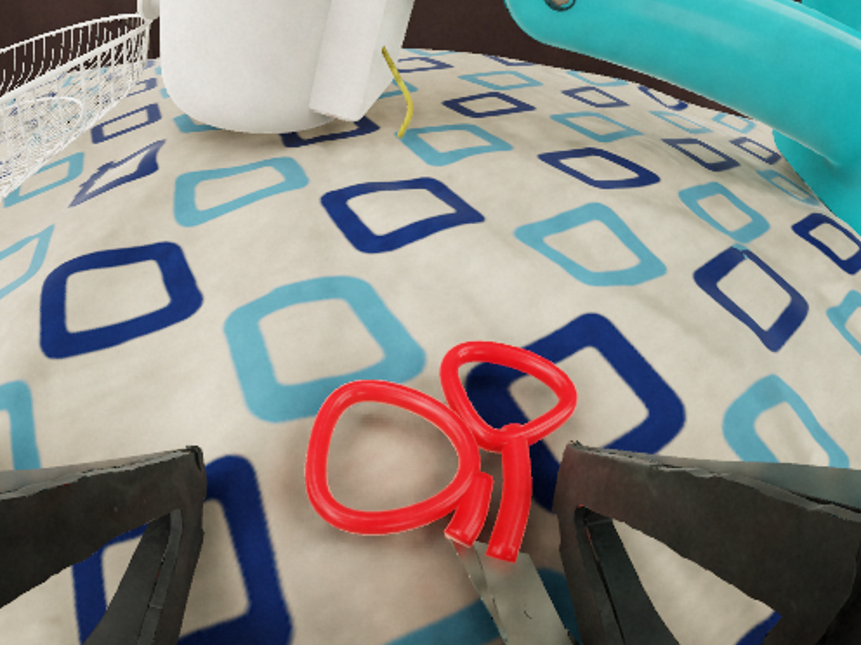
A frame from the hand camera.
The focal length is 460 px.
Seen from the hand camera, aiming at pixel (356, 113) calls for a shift up.
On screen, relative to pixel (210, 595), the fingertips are higher.
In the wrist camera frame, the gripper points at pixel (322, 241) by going up.
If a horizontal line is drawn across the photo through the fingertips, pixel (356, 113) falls above it.
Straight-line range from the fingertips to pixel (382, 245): 0.083 m.
